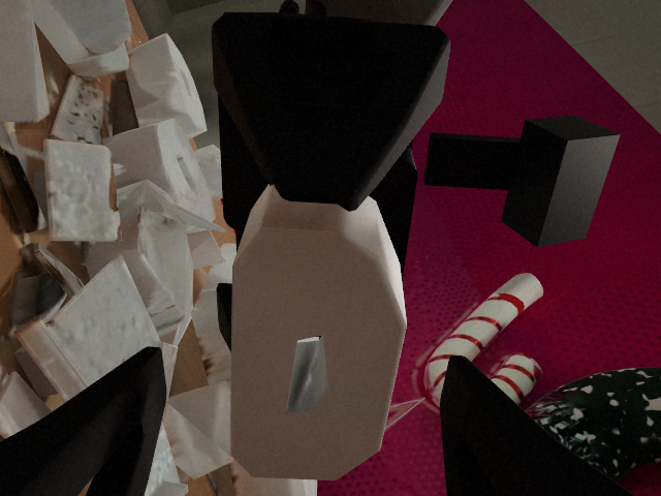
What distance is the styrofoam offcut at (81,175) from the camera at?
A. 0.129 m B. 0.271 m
B
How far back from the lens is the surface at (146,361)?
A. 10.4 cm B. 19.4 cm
A
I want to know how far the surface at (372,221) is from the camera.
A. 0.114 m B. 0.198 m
A
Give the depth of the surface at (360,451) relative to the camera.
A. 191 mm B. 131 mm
B
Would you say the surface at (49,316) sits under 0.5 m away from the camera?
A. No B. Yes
B
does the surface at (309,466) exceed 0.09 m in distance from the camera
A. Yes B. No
A
